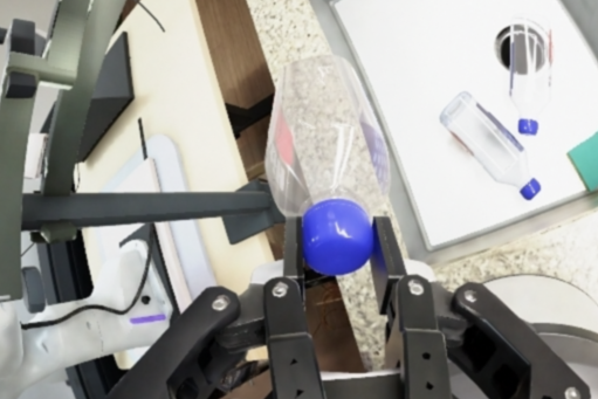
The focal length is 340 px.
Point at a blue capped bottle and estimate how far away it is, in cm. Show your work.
Pixel: (314, 135)
Edge pixels: (267, 136), (383, 136)
Size in the image = 383 − 267 = 116 px
Physical size ≈ 5.9 cm
Depth = focal length × physical size ÷ size in the image = 340 × 5.9 ÷ 116 = 17.3 cm
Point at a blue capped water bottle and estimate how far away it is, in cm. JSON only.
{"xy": [528, 54], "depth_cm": 37.9}
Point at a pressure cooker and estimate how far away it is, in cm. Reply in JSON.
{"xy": [523, 295], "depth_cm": 23.0}
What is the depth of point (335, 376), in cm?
8.2
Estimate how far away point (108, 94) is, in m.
0.77
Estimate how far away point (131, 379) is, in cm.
7.3
